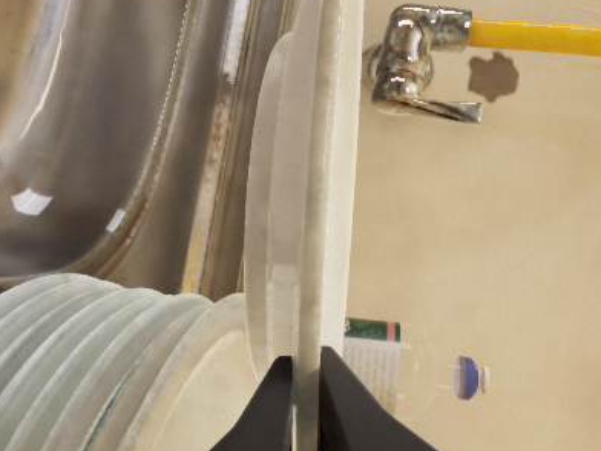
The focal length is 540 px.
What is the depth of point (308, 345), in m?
0.093
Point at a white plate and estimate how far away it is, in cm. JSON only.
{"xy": [328, 68], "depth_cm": 9.1}
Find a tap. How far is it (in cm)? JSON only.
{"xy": [403, 48], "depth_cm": 38.4}
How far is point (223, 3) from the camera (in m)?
0.450
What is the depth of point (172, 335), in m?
0.184
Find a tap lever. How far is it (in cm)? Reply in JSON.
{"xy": [388, 89], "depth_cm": 38.3}
